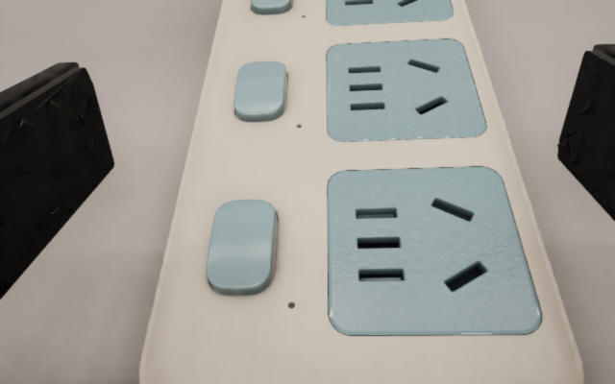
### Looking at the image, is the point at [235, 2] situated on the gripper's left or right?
Left

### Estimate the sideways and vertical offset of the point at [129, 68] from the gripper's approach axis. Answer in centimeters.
Left 7.1 centimeters, down 1.3 centimeters

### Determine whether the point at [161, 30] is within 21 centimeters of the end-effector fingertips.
Yes

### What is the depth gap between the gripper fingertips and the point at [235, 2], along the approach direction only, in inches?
2.0 inches

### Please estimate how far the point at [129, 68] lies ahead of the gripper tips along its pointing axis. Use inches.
2.8 inches

